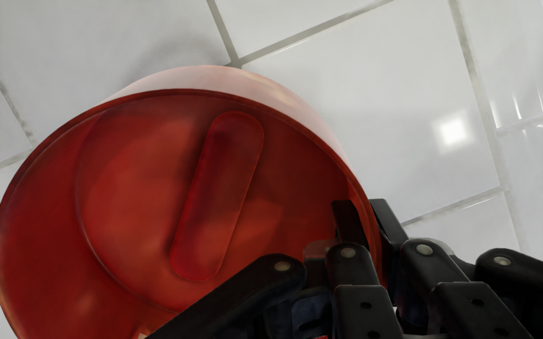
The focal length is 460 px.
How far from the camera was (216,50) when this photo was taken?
223mm

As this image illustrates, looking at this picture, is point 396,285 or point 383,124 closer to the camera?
point 396,285

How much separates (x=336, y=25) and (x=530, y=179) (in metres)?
0.130

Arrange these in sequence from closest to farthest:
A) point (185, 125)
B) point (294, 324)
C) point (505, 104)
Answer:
point (294, 324) < point (185, 125) < point (505, 104)

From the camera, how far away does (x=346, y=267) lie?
4.68 inches

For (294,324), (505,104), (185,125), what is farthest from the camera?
(505,104)

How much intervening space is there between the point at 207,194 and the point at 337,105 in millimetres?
84

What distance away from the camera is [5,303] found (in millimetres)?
147

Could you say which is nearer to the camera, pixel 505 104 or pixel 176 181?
pixel 176 181

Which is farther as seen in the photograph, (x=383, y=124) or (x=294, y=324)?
(x=383, y=124)

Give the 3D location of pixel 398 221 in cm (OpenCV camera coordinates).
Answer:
(4.1, 1.7, 14.9)

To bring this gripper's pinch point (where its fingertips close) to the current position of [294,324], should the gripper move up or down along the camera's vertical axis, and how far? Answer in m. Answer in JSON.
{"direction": "down", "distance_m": 0.020}

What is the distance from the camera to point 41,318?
161 millimetres

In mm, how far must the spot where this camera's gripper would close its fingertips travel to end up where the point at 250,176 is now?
46

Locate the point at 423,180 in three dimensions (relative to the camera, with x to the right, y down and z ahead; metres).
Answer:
(0.079, 0.006, 0.243)

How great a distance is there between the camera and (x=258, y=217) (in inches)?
7.88

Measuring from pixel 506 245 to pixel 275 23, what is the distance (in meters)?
0.171

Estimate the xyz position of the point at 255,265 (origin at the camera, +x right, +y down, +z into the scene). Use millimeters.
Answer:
(-4, 25, 121)

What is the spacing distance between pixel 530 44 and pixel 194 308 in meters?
0.204

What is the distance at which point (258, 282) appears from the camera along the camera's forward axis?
0.374 ft

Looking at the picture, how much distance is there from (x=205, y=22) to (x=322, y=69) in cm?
6.0

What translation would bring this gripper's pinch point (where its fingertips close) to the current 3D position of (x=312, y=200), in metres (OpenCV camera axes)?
(-0.015, -0.007, 0.025)

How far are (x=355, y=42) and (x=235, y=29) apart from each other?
0.058m

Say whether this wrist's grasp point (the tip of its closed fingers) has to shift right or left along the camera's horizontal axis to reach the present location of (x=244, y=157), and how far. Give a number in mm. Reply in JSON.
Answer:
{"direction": "left", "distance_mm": 42}

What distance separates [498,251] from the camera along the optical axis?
4.88 inches

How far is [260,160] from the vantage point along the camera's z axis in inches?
7.54

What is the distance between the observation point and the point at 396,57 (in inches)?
8.83
